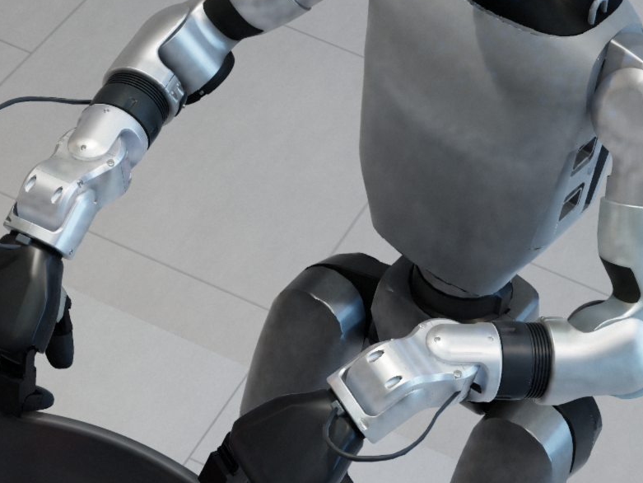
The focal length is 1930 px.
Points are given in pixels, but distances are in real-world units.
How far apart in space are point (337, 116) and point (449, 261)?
4.805ft

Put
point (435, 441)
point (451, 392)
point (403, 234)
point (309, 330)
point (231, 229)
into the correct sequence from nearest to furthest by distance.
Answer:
1. point (451, 392)
2. point (403, 234)
3. point (309, 330)
4. point (435, 441)
5. point (231, 229)

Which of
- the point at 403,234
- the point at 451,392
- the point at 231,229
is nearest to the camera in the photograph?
the point at 451,392

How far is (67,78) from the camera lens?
3.04 meters

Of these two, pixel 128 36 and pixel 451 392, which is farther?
pixel 128 36

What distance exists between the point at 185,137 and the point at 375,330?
49.59 inches

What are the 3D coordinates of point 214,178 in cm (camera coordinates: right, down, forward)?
(-16.2, -9.5, 292.5)

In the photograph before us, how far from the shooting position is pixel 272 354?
1820 millimetres

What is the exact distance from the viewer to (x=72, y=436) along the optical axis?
4.956 ft

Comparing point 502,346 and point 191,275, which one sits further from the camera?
point 191,275

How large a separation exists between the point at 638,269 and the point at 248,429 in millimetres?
315

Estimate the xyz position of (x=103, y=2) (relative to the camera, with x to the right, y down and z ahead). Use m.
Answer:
(-0.360, -0.393, 3.193)

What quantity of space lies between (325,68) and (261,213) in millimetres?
371

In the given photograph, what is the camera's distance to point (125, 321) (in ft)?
8.83

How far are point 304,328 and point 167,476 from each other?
33.5 centimetres

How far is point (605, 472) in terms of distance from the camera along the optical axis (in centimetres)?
261.0

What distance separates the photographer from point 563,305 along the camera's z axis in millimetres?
2830

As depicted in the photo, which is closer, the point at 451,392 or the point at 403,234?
the point at 451,392

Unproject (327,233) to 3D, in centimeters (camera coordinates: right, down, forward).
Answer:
(0.9, -1.2, 287.2)

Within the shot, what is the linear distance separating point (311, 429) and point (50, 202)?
0.27 m

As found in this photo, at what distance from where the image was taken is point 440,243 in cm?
161.2

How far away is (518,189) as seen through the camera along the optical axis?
1.52m

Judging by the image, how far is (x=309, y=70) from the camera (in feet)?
10.30
